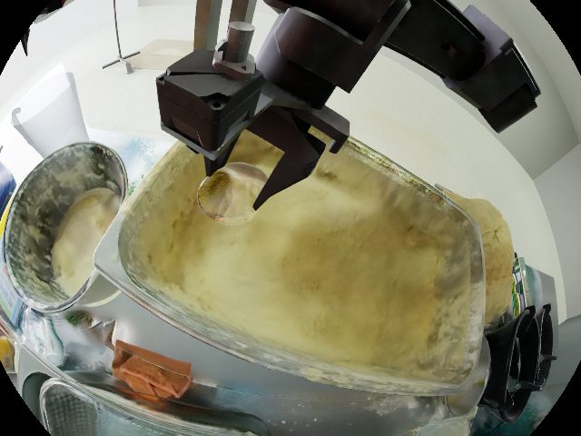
The white plastic jug at pixel column 55, row 126 or the spot at column 487, row 275, which one's closer?
Answer:
white plastic jug at pixel column 55, row 126
Which of the spot at column 467, row 355 and the spot at column 479, row 55 is the camera farther from?
Answer:
spot at column 467, row 355
The spot at column 426, row 321 to the white plastic jug at pixel column 55, row 126, how far? Give it in metres. Just the number.
Answer:
0.737
I'd like to know the distance between the spot at column 487, row 275 and the spot at column 412, row 348. Give it in metres. Just the number.
Answer:
0.237
What's the spatial distance between the spot at column 131, row 364 and the spot at column 479, row 55? Give it in metres. Just the number.
Answer:
0.522
How far is it from the spot at column 467, row 355 over to the spot at column 189, row 322? Give it in metres. Just the number.
Answer:
0.392
The spot at column 131, row 364: more than 0.088 m from the lens or not? (Y/N)
Answer:
Y
